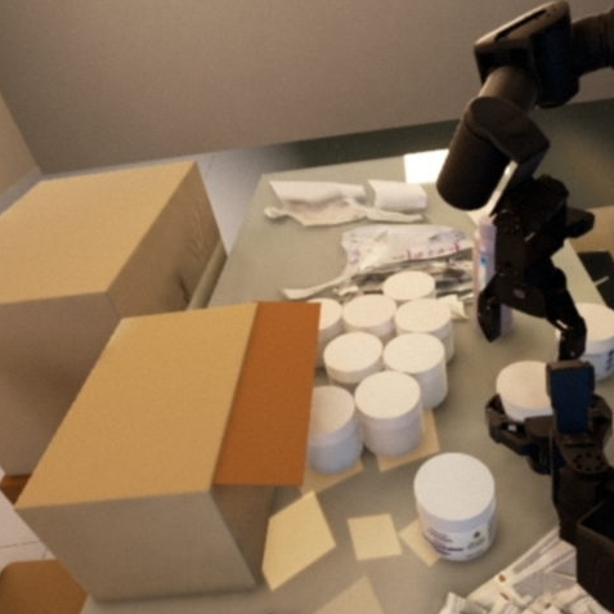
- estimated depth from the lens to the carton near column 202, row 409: 71 cm
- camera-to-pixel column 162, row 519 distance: 65 cm
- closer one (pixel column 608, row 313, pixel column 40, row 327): pixel column 608, row 313
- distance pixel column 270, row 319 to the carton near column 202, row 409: 19 cm
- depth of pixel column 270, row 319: 86 cm
